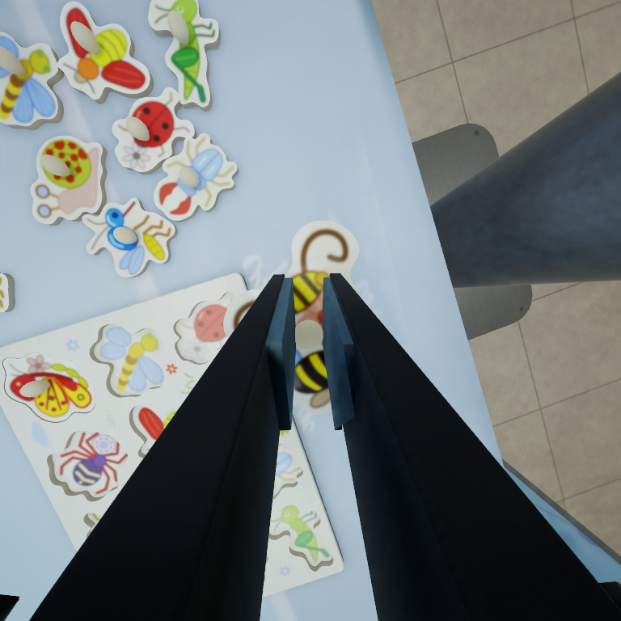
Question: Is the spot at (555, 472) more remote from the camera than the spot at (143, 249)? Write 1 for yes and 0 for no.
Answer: 1

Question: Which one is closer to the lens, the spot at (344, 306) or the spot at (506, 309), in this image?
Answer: The spot at (344, 306).

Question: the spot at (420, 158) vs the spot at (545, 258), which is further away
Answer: The spot at (420, 158).

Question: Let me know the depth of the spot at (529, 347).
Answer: 96.9 cm.

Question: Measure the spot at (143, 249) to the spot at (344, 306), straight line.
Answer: 18.3 cm.

